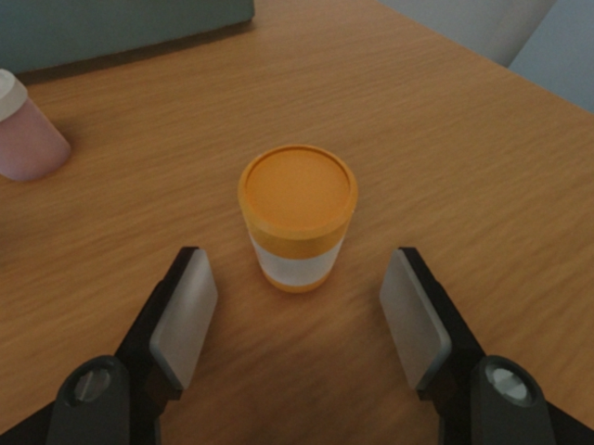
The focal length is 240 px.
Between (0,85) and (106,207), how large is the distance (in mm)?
92

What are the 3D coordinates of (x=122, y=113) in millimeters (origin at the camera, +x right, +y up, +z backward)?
(-153, 96, -209)

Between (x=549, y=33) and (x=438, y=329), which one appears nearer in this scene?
(x=438, y=329)

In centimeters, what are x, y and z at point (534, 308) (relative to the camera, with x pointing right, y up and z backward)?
(12.7, -4.6, -12.8)

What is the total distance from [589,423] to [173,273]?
18.3 centimetres

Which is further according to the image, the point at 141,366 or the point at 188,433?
the point at 188,433

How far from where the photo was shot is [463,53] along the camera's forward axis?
0.881ft

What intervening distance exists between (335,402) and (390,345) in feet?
0.12

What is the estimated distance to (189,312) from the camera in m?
0.08

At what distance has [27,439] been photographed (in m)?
0.05

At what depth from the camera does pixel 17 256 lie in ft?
0.46

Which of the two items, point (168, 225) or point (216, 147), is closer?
point (168, 225)

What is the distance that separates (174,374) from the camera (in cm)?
6.9

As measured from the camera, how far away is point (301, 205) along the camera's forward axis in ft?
0.26

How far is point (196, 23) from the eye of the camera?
252 mm

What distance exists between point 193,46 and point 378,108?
0.729ft

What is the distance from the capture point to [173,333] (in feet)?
0.22
